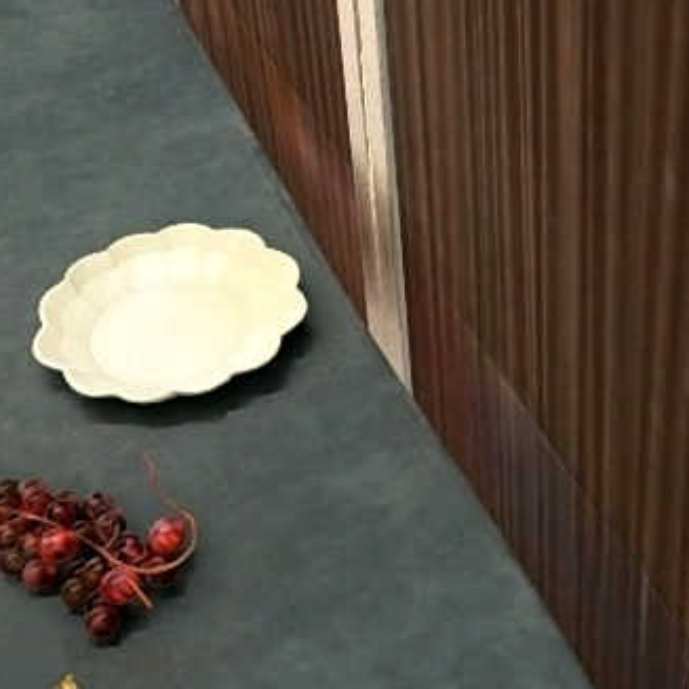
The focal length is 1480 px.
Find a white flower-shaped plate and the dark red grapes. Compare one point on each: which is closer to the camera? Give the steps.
White flower-shaped plate: pixel (156, 329), depth ~ 97.0 cm
Dark red grapes: pixel (112, 574), depth ~ 77.4 cm
Depths: 77.4 < 97.0
Answer: dark red grapes
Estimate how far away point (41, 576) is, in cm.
79.8
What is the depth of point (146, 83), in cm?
122.2
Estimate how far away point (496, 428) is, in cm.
120.3
